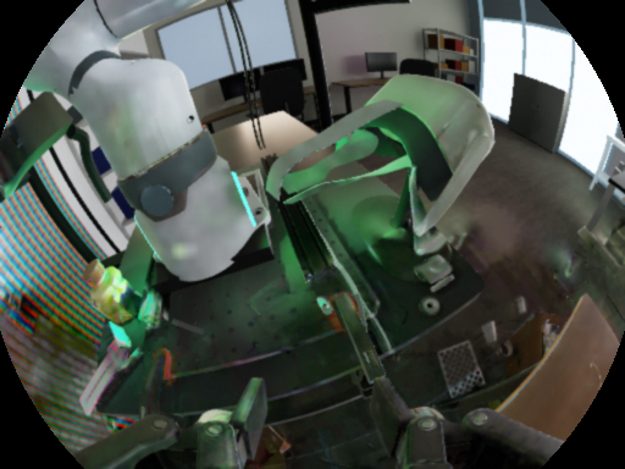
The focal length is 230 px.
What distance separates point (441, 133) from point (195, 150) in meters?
0.221

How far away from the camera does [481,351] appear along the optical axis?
0.818 metres

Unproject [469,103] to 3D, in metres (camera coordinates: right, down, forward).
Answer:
(0.140, -0.117, 0.142)

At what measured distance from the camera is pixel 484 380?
0.707 meters

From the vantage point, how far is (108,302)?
228 mm

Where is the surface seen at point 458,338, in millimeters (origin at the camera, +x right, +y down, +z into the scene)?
(756, 541, 908)

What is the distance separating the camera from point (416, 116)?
7.06 inches

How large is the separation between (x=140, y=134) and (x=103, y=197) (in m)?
0.338

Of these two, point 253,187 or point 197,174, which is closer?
point 197,174

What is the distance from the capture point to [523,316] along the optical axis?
2.787ft

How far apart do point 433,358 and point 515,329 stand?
56.2 centimetres

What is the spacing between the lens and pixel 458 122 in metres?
0.150

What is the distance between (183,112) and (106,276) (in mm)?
281

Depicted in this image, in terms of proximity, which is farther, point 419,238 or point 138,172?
point 419,238

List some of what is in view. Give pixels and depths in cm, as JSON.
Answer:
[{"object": "yellow container", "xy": [115, 307], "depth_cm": 23.8}]

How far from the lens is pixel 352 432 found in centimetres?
70.4

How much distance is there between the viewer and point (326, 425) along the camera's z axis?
2.452 ft

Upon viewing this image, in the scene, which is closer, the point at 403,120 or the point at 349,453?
the point at 403,120
